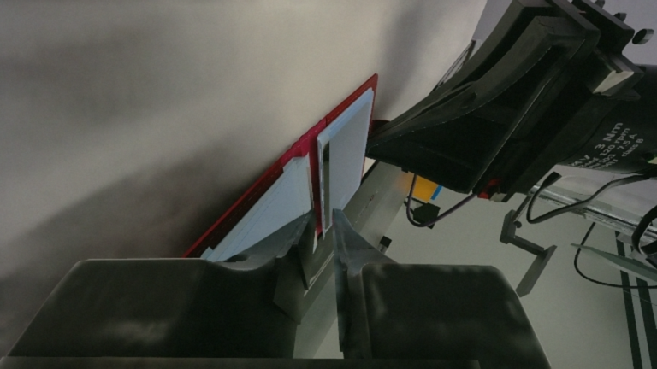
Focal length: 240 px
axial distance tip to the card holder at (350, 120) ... 3.2 cm
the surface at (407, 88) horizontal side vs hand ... right
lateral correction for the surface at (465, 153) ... right
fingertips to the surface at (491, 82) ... 10.9 cm
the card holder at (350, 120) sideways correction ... right 1.5 cm
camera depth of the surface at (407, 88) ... 23.7 cm
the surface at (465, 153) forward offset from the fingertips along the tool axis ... 3.6 cm
